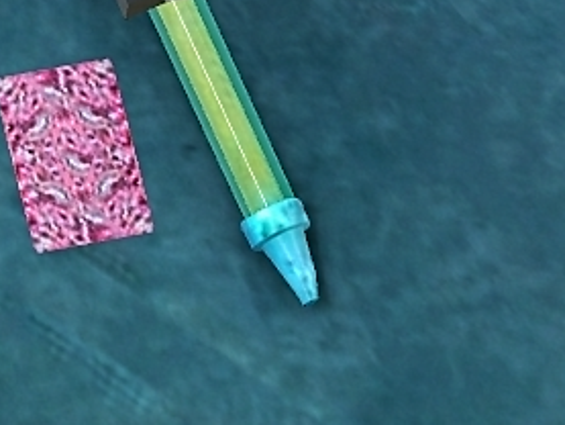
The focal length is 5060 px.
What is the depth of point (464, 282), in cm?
239.2
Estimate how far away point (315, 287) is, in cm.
236.7
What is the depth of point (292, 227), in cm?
236.5
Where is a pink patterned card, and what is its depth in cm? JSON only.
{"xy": [76, 131], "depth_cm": 239.5}
